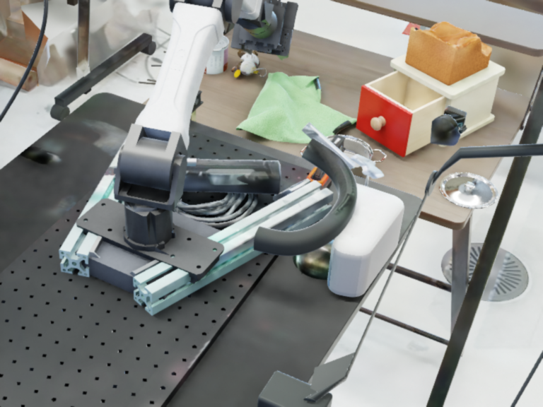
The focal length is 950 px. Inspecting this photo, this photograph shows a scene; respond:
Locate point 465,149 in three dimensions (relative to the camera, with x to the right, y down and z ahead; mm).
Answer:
(245, -68, 1193)

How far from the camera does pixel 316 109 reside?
174.3 centimetres

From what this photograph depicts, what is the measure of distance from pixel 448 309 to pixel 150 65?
140.1 centimetres

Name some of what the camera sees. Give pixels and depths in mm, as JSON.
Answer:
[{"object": "wooden box", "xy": [396, 111], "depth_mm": 1601}, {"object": "green towel", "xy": [272, 118], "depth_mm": 1666}, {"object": "dark gray cylinder", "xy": [246, 179], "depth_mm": 1360}, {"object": "steel pot lid", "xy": [469, 189], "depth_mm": 1570}]

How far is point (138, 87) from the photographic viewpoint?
3094mm

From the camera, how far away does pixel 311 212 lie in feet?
4.435

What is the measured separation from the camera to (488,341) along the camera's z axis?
2.298 meters

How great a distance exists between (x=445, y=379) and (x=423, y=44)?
664mm

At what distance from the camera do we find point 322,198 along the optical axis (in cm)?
135.6

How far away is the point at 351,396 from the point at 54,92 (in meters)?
1.485

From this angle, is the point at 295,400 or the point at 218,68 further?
the point at 218,68

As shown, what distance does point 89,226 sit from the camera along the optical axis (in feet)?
4.173

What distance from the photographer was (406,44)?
342.9 centimetres

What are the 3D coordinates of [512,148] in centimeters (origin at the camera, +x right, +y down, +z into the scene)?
(29.7, -6.8, 116.7)

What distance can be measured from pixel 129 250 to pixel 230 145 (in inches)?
13.15

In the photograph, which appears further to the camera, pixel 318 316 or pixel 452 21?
pixel 452 21

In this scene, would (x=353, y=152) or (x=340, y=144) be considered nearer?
(x=340, y=144)

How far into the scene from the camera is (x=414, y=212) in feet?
4.678
